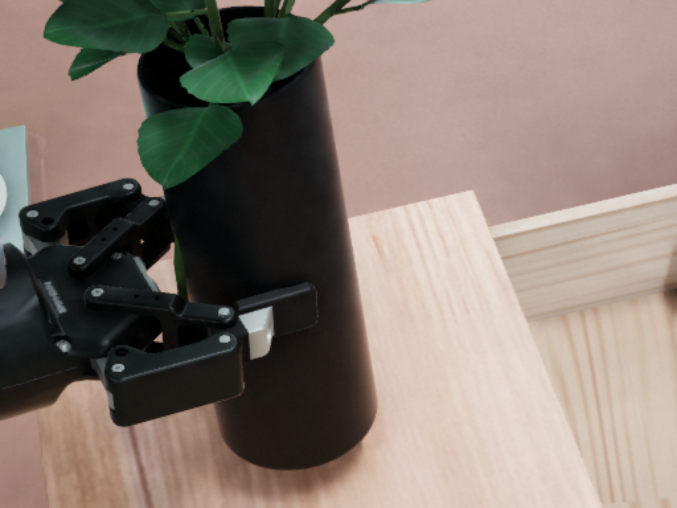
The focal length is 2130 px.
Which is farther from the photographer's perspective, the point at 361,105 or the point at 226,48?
the point at 361,105

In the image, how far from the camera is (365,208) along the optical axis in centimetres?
153.4

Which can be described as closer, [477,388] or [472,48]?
[477,388]

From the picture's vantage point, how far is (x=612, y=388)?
1180 millimetres

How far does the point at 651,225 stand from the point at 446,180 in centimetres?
35.8

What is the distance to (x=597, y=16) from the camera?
5.520 ft

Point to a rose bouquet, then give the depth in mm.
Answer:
(257, 58), 815 mm

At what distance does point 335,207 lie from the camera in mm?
941

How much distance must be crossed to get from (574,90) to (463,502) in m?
0.66

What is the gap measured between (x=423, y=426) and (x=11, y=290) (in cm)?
24.2

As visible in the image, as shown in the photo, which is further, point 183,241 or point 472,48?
point 472,48

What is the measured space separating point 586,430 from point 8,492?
0.40 metres

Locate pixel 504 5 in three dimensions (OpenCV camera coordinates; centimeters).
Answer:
(13.3, -19.9, 171.2)

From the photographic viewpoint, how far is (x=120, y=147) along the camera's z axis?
163.3 centimetres

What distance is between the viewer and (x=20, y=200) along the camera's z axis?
157.7cm

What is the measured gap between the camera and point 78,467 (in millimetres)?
1065

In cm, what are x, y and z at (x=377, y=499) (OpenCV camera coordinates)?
(1.9, 11.7, 102.0)

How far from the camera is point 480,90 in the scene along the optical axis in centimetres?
162.6
